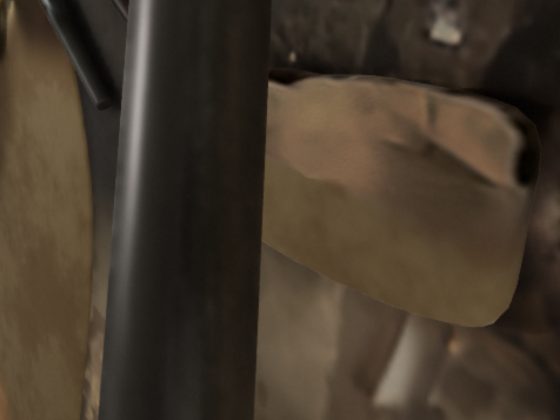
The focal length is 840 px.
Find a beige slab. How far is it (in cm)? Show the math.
Position in the image: (373, 220)
Edges: (369, 296), (412, 81)
Span in the image = sqrt((412 - 369)^2 + (296 - 81)^2) = 219 px
Physical span ≈ 7.4 cm
Depth = focal length * physical span / span in the image = 840 * 7.4 / 219 = 28.4 cm
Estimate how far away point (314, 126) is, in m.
0.29
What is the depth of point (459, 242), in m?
0.25
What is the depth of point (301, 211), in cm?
30.1
